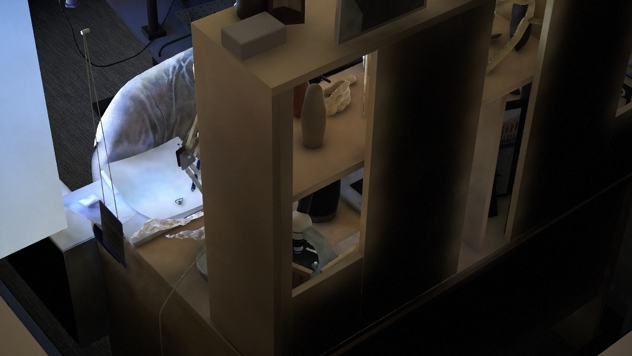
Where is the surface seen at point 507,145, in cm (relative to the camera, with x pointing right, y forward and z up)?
(45.7, 257.0, 7.7)

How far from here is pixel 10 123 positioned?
232.2 cm

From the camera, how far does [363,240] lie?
84.91 inches

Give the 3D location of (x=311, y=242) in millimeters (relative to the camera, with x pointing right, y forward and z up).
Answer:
(-8, 2246, -135)

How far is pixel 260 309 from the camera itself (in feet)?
6.974

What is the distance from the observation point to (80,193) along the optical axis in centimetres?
267.0

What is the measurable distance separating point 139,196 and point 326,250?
2.081 ft

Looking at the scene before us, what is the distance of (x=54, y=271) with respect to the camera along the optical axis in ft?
9.369

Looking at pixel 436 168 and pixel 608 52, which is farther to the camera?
pixel 608 52

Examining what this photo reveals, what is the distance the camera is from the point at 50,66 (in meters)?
4.459

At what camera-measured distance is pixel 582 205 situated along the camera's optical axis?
268.9 cm

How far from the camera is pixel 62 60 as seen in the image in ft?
14.750

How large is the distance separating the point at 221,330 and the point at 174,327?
0.281m

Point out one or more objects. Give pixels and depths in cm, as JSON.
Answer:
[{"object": "desk lamp", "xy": [186, 153], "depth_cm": 221.3}, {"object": "smooth tapered cylinder", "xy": [314, 104], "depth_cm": 198.9}, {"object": "crumpled translucent strip", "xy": [162, 224], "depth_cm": 251.0}]

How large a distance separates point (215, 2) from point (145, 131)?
0.818m

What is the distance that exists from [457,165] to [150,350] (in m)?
1.041

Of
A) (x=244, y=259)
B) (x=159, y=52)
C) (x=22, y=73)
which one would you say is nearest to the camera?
(x=244, y=259)
